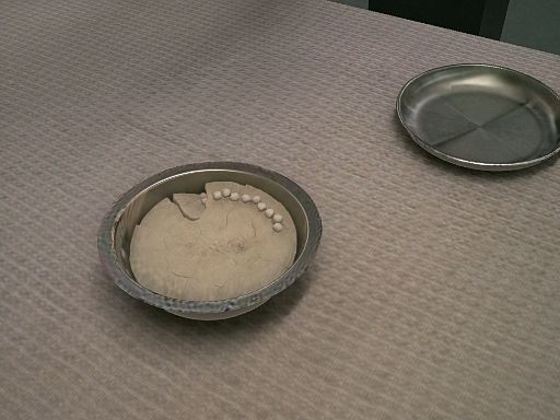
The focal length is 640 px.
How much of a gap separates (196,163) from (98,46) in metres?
0.268

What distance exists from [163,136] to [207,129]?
0.037 meters

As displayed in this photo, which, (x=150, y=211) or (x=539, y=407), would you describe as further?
(x=150, y=211)

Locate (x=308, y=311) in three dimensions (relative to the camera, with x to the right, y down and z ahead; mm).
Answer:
(18, 63, 395)

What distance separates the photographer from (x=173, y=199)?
1.420ft

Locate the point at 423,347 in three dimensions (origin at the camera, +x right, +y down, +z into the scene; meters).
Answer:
(0.085, 0.081, 0.374)

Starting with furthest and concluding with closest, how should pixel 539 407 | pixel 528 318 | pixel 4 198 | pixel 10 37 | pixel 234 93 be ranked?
pixel 10 37 > pixel 234 93 > pixel 4 198 > pixel 528 318 > pixel 539 407

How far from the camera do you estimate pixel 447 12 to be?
0.738 metres

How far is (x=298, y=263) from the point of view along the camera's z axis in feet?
1.228

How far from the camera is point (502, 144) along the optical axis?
509 millimetres

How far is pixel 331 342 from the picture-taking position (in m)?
0.378

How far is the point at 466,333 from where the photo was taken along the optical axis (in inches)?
14.99

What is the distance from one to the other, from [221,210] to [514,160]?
23.5 centimetres

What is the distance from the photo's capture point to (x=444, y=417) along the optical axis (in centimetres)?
34.2

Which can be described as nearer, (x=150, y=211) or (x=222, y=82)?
(x=150, y=211)

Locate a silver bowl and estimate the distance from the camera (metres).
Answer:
[184,176], 0.436 metres

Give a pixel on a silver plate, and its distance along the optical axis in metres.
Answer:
(435, 102), 0.554 metres

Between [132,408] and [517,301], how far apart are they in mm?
240

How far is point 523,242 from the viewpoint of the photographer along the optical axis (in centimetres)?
43.3
